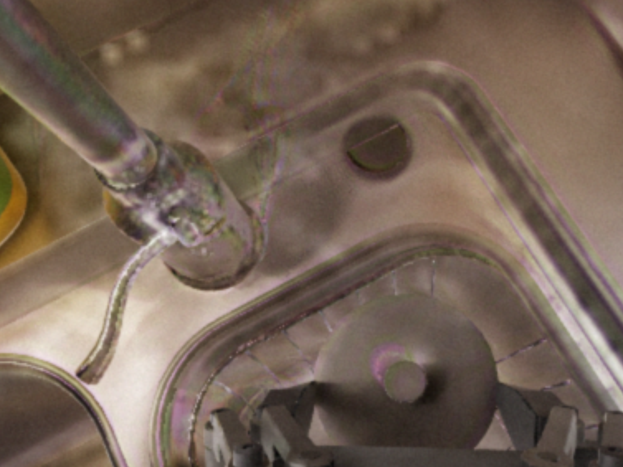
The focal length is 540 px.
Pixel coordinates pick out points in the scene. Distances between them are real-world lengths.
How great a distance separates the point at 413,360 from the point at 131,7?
0.801 feet

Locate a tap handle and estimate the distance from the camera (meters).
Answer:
(109, 332), 0.209 meters

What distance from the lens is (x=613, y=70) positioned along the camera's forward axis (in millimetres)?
285

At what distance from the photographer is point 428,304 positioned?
0.225m

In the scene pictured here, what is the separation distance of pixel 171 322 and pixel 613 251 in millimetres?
225

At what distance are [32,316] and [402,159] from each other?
0.697 ft

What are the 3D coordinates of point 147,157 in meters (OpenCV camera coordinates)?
(-0.054, -0.025, 0.191)

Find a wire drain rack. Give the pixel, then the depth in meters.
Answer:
(369, 281), 0.279 meters

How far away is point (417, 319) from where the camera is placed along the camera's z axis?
22.3cm

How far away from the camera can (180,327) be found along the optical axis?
0.919ft

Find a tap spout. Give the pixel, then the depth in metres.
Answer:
(157,190), 0.199 metres

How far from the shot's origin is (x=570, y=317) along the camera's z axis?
0.840ft

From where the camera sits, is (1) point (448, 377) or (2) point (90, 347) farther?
(2) point (90, 347)

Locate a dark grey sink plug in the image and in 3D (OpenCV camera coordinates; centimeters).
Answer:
[435,357], at (5.2, 5.2, 21.7)

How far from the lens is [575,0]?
0.301m

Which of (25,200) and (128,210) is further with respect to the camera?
(25,200)

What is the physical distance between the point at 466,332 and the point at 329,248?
91 millimetres

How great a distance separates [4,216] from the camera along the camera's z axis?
27.9 cm

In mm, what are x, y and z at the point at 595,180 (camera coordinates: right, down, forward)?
(145, -26, 266)

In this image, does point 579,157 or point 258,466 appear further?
point 579,157

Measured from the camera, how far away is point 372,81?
0.298 metres
